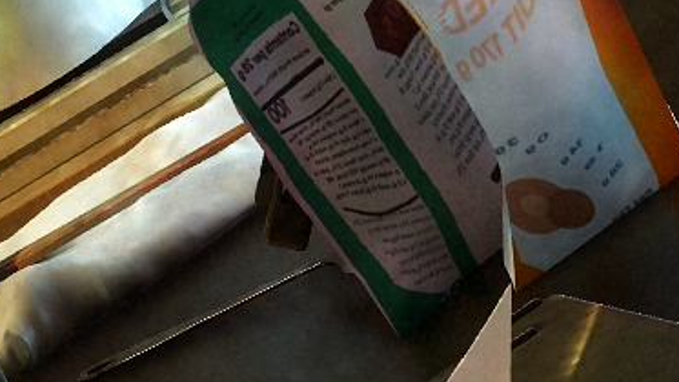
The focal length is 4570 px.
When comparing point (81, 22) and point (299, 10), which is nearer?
point (299, 10)

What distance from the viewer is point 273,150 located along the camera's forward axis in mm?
2028

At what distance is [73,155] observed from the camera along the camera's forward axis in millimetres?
2804

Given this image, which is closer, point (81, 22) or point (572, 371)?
point (572, 371)

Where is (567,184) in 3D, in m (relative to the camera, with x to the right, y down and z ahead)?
(0.100, -0.003, 2.009)

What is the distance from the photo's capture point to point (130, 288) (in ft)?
7.753

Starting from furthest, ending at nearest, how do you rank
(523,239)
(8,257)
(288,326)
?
(8,257)
(288,326)
(523,239)

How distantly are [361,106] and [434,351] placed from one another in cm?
12.5

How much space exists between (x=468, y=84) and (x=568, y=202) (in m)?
0.073

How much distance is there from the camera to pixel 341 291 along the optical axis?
7.131 feet

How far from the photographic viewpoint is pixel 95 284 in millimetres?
2360

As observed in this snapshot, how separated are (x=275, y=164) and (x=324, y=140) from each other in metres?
0.031

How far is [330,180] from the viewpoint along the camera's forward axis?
204.4 cm

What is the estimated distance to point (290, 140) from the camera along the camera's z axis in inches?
80.12

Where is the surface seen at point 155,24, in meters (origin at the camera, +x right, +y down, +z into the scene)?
(-0.113, -0.102, 2.813)

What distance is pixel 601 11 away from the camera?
6.713 ft

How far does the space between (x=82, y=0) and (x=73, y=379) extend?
0.560m

